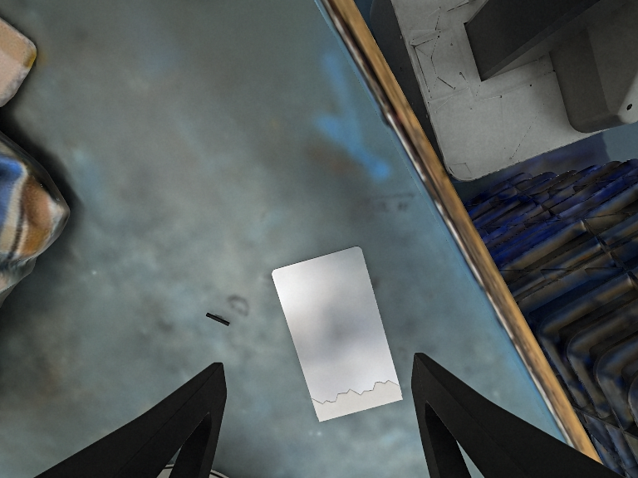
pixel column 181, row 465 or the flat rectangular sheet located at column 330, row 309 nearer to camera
pixel column 181, row 465
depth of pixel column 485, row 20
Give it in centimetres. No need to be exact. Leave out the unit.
61
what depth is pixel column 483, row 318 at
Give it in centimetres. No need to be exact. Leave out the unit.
19
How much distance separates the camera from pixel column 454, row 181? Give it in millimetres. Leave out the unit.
756
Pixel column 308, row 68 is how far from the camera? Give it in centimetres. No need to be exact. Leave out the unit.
17
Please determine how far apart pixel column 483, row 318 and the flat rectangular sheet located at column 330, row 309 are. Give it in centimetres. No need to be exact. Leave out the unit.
9
